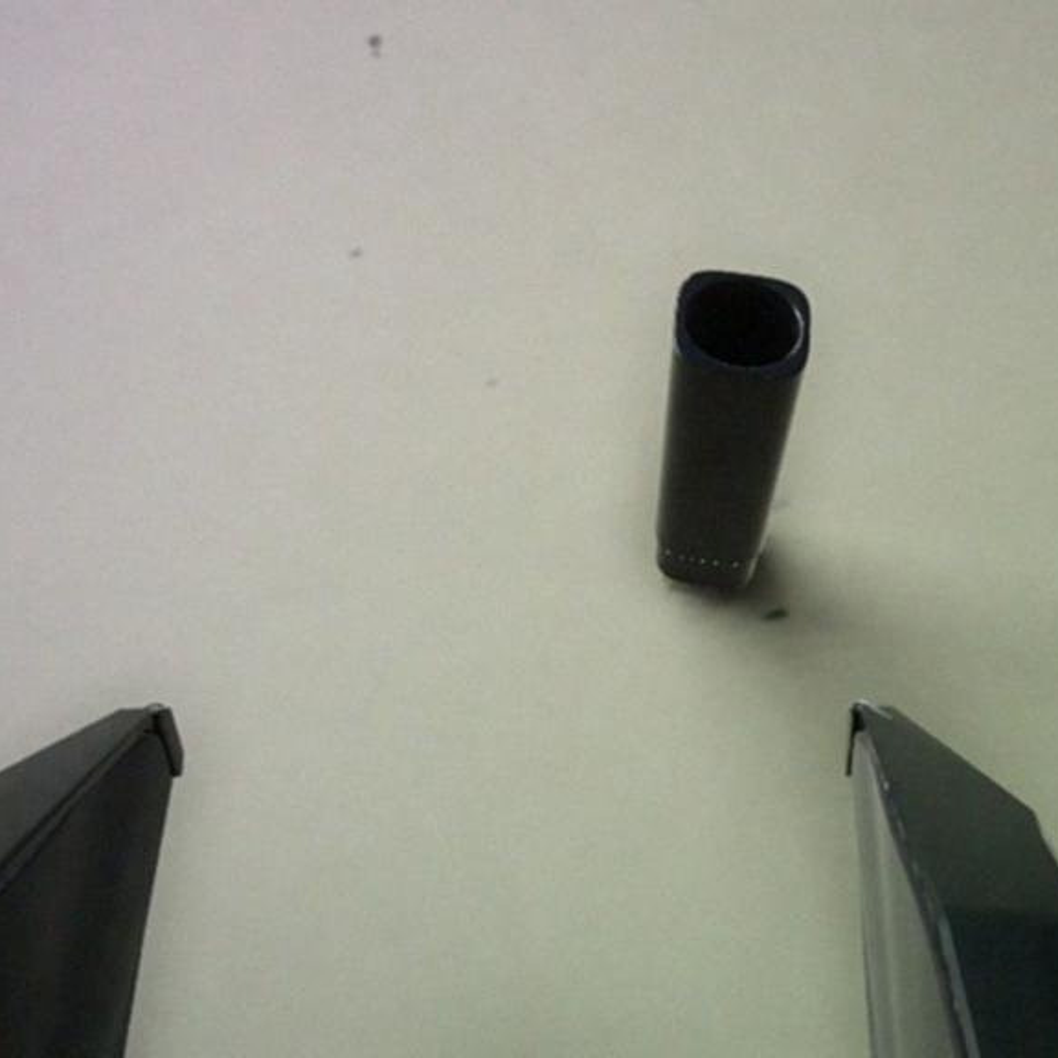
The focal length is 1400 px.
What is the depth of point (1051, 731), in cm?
12.8
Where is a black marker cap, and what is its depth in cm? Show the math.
Location: (744, 382)
Edges: (663, 423), (789, 436)
Size in pixels = sqrt((789 - 663)**2 + (436 - 423)**2) = 127 px
True size ~ 1.0 cm
Depth = focal length * true size / size in pixels = 1400 * 1.0 / 127 = 11.0 cm
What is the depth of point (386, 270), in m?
0.155
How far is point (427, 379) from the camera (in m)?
0.147
